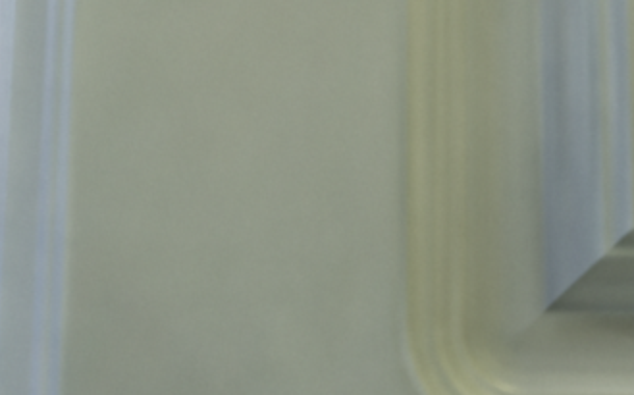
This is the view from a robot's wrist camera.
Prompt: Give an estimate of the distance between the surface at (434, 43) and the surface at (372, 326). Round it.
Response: 4 cm

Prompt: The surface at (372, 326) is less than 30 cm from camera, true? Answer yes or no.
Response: yes

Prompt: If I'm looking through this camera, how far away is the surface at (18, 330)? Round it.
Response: 15 cm

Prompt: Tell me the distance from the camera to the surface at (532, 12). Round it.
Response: 16 cm

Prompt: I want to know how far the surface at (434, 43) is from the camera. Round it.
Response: 16 cm

